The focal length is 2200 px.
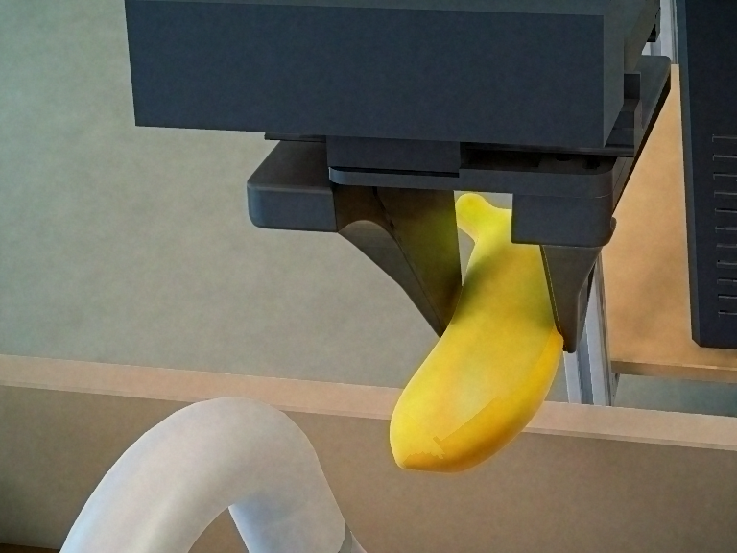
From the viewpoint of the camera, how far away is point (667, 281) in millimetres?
1177

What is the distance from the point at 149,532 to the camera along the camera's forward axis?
1.151 ft

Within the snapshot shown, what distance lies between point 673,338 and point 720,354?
0.027m

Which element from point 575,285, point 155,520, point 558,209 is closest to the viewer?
point 155,520

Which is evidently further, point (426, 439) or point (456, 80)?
point (426, 439)

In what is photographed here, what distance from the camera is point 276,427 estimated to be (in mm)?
379

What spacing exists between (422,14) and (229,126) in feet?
0.146

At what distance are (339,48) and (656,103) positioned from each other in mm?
137

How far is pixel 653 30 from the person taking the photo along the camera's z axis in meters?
0.525

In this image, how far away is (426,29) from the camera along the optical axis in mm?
398

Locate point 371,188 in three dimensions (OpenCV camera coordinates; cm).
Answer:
(0.1, -2.0, 49.9)

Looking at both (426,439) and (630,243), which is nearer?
(426,439)

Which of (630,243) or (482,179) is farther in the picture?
(630,243)

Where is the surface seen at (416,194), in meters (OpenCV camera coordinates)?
(0.012, -0.020, 0.534)

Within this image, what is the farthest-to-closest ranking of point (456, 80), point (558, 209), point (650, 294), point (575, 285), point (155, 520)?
point (650, 294) → point (575, 285) → point (558, 209) → point (456, 80) → point (155, 520)

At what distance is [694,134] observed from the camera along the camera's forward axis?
40.50 inches

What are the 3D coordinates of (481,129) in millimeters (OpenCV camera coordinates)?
(21, -27, 403)

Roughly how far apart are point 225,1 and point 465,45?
0.046m

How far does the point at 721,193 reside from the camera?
1.049 metres

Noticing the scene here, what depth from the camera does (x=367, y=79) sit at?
0.405 meters

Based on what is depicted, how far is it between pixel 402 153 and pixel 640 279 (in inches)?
28.85

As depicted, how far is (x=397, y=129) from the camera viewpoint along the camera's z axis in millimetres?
407

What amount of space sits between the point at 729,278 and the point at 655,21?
1.908 ft
